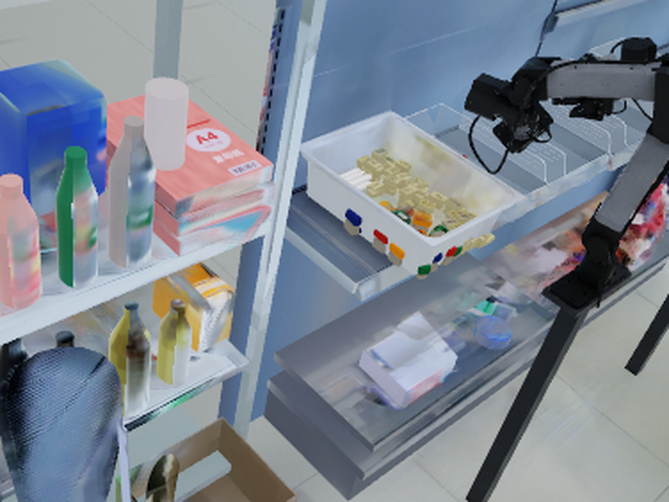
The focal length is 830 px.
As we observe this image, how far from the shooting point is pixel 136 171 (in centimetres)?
124.4

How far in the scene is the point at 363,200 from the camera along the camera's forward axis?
1.536m

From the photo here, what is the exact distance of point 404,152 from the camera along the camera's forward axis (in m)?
1.779

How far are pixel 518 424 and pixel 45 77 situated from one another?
4.055ft

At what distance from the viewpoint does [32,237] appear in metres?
1.180

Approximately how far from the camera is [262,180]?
4.846 ft

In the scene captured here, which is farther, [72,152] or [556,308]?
[556,308]

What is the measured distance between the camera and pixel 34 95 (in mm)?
1320

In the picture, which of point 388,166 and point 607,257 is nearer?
point 607,257

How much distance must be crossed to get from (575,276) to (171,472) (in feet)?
3.013

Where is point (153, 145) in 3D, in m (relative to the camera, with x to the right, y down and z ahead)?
(-0.298, -0.174, 1.374)

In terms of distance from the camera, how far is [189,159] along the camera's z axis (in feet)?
4.722

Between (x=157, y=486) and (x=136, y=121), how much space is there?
0.842 m

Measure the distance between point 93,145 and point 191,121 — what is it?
7.99 inches

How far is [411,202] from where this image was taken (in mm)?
1697

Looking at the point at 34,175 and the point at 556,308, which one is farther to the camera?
the point at 556,308

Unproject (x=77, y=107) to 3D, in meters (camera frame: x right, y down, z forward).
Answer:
(-0.413, -0.230, 1.338)

